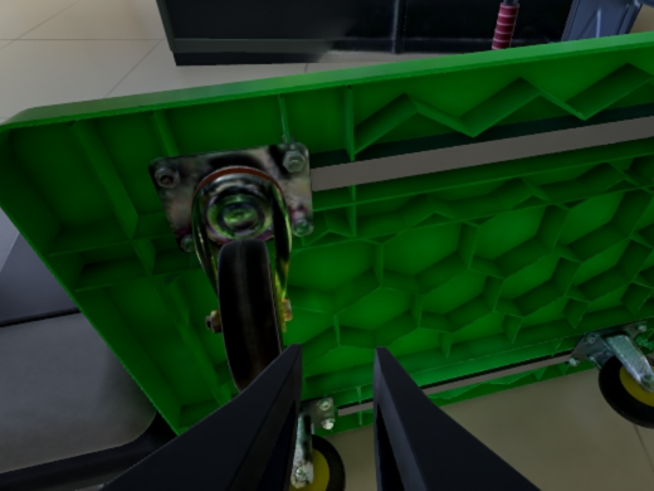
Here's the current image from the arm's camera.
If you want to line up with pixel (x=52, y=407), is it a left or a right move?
left
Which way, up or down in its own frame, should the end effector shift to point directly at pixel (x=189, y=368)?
down
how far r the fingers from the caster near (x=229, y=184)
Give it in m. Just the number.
0.163
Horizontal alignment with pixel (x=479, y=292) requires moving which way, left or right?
right
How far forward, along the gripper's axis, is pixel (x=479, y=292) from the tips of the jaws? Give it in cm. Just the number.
30.9
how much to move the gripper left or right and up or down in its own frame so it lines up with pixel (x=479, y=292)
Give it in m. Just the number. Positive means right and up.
0.150, -0.165
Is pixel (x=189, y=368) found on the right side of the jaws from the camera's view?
no
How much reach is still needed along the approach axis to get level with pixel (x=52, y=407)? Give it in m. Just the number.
0.201
